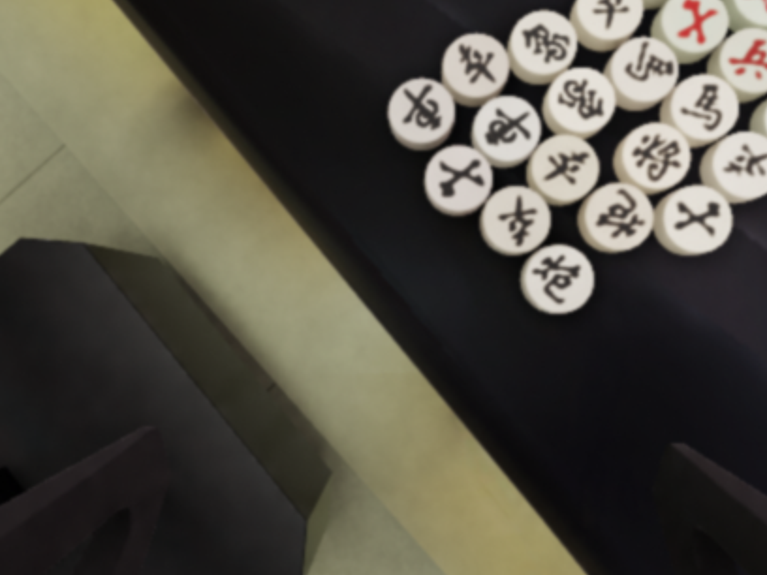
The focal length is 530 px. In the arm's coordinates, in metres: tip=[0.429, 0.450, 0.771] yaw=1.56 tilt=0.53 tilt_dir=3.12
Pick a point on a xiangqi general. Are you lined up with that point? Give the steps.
Xiangqi general: at (649, 145)
Where the gripper would land: (415, 325)
Error right in the picture ≈ 0.090 m
Error up in the picture ≈ 0.096 m
Picture right, in the arm's axes = (cos(yaw), sin(yaw)) = (cos(1.56), sin(1.56)) = (0.011, 1.000)
Picture up, in the arm's axes = (-sin(yaw), cos(yaw)) = (-1.000, 0.011)
Move = error right × picture right + error up × picture up = 0.090 × (0.011, 1.000) + 0.096 × (-1.000, 0.011) = (-0.095, 0.091) m
Target = tip + move = (0.429, 0.450) + (-0.095, 0.091) = (0.334, 0.541) m
Distance to move = √((-0.095)² + 0.091²) = 0.132 m
Lined up (within 0.02 m)? 0.132 ≥ 0.02, so no
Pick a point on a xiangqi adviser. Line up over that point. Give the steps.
Xiangqi adviser: at (702, 226)
Where the gripper would land: (415, 325)
Error right in the picture ≈ 0.109 m
Error up in the picture ≈ 0.064 m
Picture right, in the arm's axes = (cos(yaw), sin(yaw)) = (cos(1.56), sin(1.56)) = (0.011, 1.000)
Picture up, in the arm's axes = (-sin(yaw), cos(yaw)) = (-1.000, 0.011)
Move = error right × picture right + error up × picture up = 0.109 × (0.011, 1.000) + 0.064 × (-1.000, 0.011) = (-0.063, 0.110) m
Target = tip + move = (0.429, 0.450) + (-0.063, 0.110) = (0.366, 0.560) m
Distance to move = √((-0.063)² + 0.110²) = 0.127 m
Lined up to begin with (within 0.02 m)? 0.127 ≥ 0.02, so no
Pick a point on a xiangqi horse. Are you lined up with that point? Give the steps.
Xiangqi horse: at (702, 104)
Where the gripper would land: (415, 325)
Error right in the picture ≈ 0.110 m
Error up in the picture ≈ 0.112 m
Picture right, in the arm's axes = (cos(yaw), sin(yaw)) = (cos(1.56), sin(1.56)) = (0.011, 1.000)
Picture up, in the arm's axes = (-sin(yaw), cos(yaw)) = (-1.000, 0.011)
Move = error right × picture right + error up × picture up = 0.110 × (0.011, 1.000) + 0.112 × (-1.000, 0.011) = (-0.111, 0.111) m
Target = tip + move = (0.429, 0.450) + (-0.111, 0.111) = (0.318, 0.561) m
Distance to move = √((-0.111)² + 0.111²) = 0.157 m
Lined up (within 0.02 m)? 0.157 ≥ 0.02, so no
